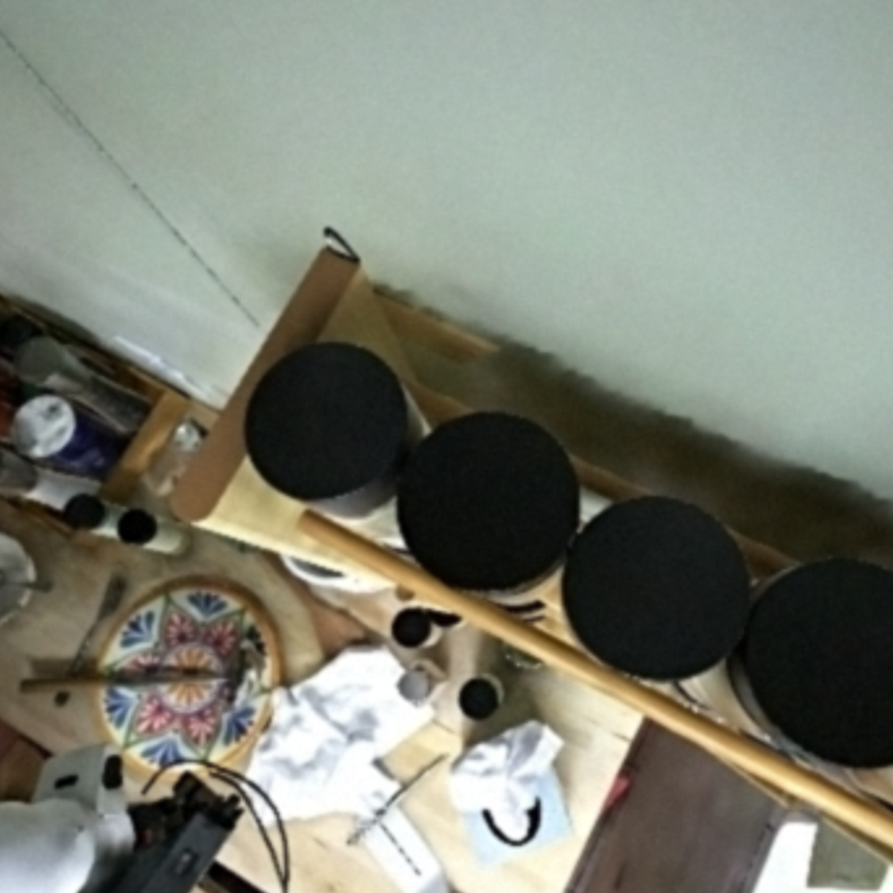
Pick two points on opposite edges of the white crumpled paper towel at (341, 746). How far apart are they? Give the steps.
Actual size: about 20.1 cm
Edge pixels: (295, 684), (385, 804)
Size in the image = sqrt((385 - 295)^2 + (804 - 684)^2) = 150 px
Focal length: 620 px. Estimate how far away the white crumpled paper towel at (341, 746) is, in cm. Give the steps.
Distance = focal length * actual size / size in the image = 620 * 20.1 / 150 = 83.1 cm
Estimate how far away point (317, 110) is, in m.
0.14
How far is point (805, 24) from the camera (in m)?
0.07
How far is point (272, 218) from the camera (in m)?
0.20
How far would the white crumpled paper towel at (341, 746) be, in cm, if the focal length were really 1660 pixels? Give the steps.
Distance = focal length * actual size / size in the image = 1660 * 20.1 / 150 = 222.4 cm
